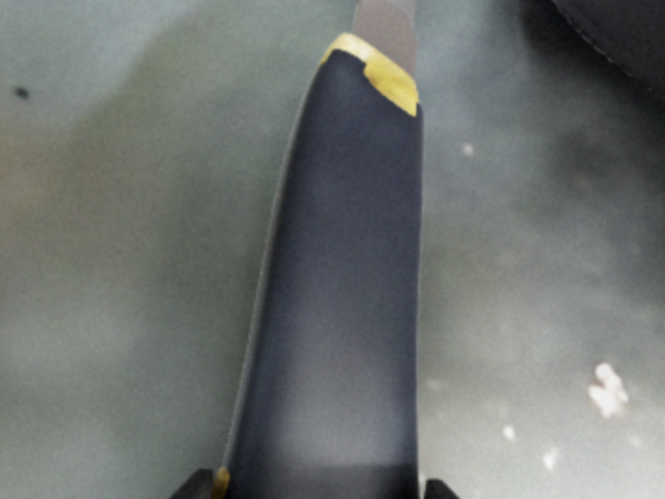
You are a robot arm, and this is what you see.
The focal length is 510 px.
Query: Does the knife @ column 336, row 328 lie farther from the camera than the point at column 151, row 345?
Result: No.
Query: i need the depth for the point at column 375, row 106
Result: Approximately 13.2 centimeters.
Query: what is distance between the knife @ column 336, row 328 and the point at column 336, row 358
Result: Approximately 0.6 centimeters.
